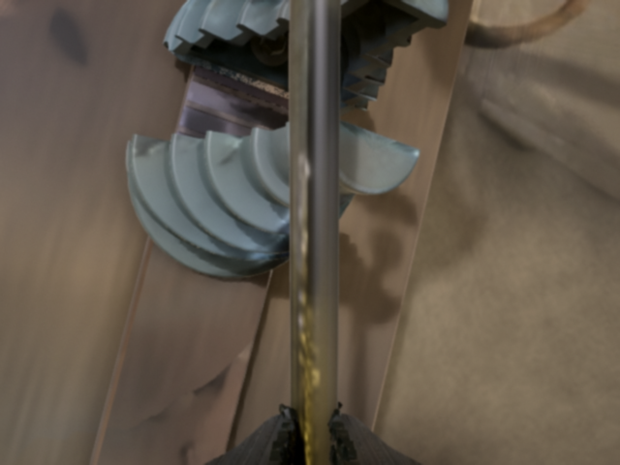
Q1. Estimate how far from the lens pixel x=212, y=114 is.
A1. 33.6 centimeters.

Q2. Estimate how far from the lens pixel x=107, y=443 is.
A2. 31.9 centimeters.

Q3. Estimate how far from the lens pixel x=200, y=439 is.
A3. 34.0 centimeters.

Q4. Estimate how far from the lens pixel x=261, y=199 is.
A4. 25.8 centimeters.

